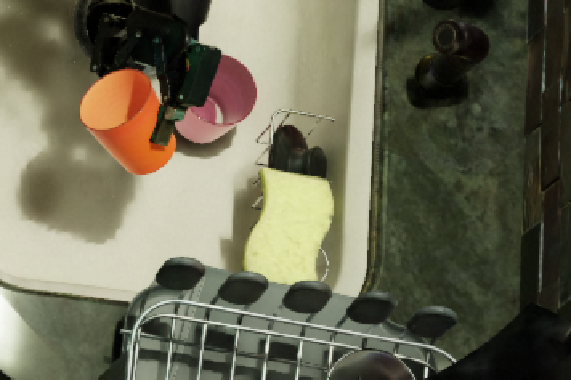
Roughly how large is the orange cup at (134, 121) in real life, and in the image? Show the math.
Actual span ~ 10.3 cm
Edge pixels: (96, 80), (169, 158)
Apparent span = sqrt((169 - 96)**2 + (158 - 80)**2) = 107 px
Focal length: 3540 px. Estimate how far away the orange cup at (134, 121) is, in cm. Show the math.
Depth = focal length * actual span / apparent span = 3540 * 10.3 / 107 = 340.8 cm
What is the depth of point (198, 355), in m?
3.249
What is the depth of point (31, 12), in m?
3.598
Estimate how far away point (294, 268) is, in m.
3.382
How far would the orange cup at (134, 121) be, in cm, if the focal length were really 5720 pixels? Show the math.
Depth = focal length * actual span / apparent span = 5720 * 10.3 / 107 = 550.6 cm
